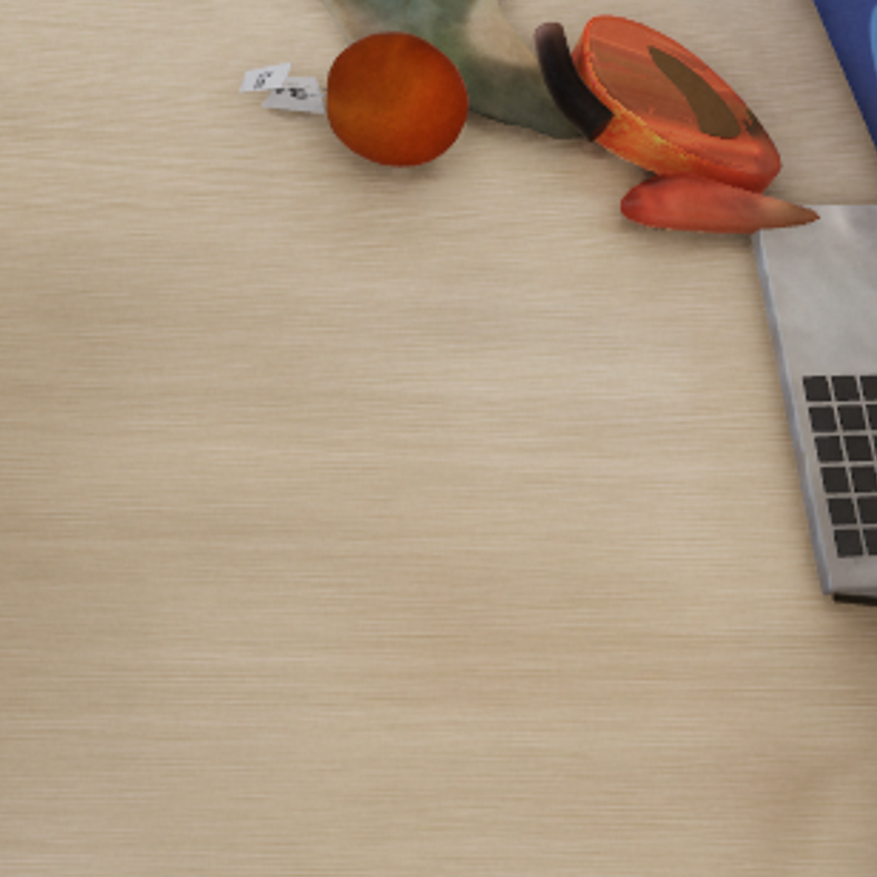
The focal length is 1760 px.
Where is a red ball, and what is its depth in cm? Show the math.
Pixel: (400, 123)
Opposite edges: (344, 48), (446, 150)
Size in the image = √((446 - 344)² + (150 - 48)²) = 144 px
Real size ≈ 7.8 cm
Distance = focal length × real size / size in the image = 1760 × 7.8 / 144 = 95.3 cm
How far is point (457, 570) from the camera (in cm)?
90.6
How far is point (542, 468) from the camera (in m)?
0.94
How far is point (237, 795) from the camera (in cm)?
84.2
